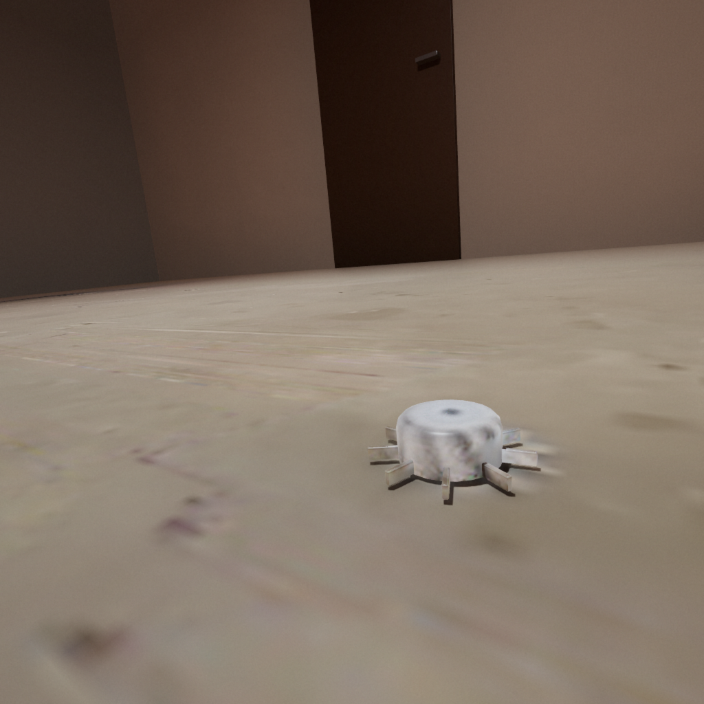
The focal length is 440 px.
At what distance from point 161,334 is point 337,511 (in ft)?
1.58

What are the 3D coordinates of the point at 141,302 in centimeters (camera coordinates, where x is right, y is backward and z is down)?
(-55.3, -114.7, -12.9)

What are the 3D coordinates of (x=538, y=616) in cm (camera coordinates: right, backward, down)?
(3.8, -8.9, 5.4)

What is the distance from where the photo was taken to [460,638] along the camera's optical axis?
0.09 m

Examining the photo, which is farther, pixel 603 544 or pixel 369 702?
pixel 603 544

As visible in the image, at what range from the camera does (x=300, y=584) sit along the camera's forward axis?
10.4cm

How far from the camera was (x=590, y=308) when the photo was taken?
17.78 inches

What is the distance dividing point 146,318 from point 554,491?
29.55 inches

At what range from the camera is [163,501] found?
14.8 cm

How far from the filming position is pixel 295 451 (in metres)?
0.18

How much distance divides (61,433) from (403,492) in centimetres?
18.5

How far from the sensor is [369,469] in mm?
157

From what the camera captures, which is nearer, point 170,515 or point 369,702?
point 369,702

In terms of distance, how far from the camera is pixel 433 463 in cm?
14.1

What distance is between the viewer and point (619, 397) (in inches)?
7.97

